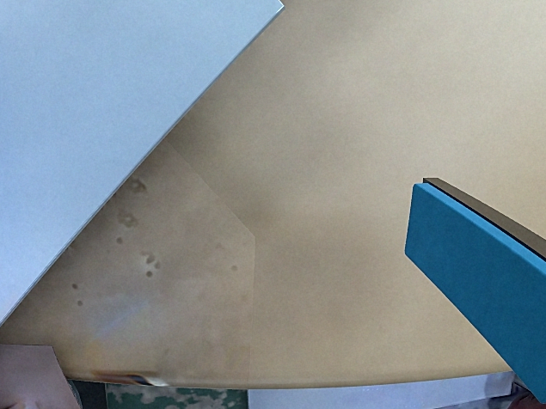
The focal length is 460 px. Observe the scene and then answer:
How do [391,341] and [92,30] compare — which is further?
[391,341]

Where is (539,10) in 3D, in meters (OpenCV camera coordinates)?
(0.178, -0.124, 0.251)

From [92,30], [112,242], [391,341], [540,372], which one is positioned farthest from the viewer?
[391,341]

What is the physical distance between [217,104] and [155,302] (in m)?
0.101

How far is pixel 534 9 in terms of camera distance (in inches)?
9.84

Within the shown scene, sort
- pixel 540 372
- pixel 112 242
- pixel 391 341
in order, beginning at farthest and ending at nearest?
pixel 391 341
pixel 112 242
pixel 540 372

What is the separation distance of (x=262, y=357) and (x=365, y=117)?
0.131 meters

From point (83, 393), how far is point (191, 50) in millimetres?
619

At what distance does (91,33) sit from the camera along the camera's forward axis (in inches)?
6.29

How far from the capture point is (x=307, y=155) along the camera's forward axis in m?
0.226

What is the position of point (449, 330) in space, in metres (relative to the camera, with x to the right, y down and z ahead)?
(0.100, 0.068, 0.240)

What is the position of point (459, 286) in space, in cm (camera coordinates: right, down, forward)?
(3.3, 1.4, 7.5)

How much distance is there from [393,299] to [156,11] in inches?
6.97

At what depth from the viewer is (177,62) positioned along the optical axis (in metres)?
0.162

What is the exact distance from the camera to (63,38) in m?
0.159

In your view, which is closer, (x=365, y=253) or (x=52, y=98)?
(x=52, y=98)

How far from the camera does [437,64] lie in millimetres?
238

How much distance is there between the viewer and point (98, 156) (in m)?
0.165

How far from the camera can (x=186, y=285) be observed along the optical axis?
21.7cm

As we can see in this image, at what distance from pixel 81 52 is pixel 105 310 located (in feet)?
0.404

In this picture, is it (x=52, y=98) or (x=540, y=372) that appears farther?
(x=52, y=98)

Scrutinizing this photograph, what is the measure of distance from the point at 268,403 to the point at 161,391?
0.747 ft

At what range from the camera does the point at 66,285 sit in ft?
0.681
